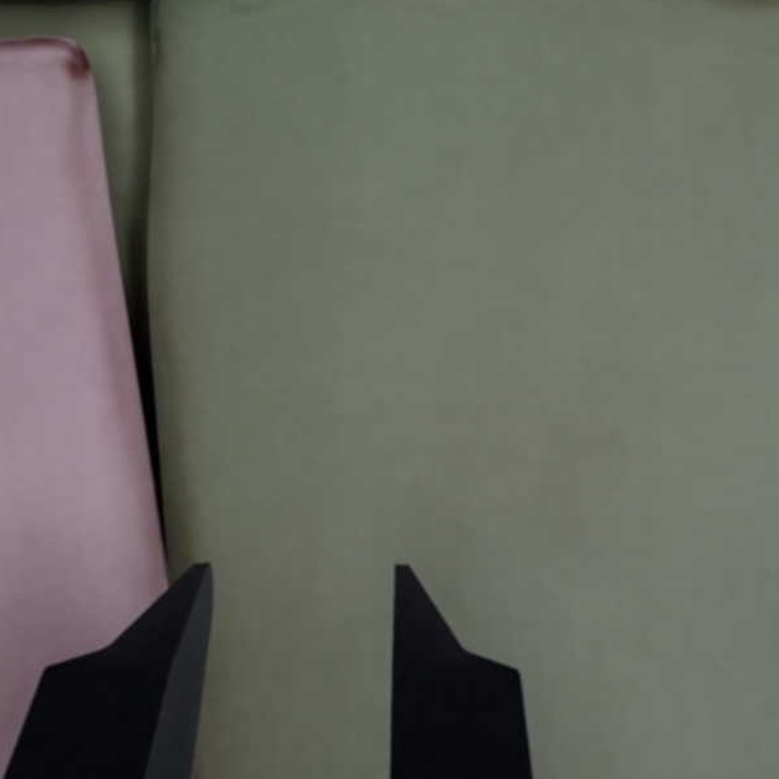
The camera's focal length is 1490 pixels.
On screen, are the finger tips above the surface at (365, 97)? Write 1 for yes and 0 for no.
0

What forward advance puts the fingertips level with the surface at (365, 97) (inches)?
4 inches

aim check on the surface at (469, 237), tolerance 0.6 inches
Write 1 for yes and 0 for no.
0

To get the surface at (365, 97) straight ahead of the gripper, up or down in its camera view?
up

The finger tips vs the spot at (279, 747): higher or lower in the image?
higher

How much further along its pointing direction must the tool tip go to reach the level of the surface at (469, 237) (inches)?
4 inches

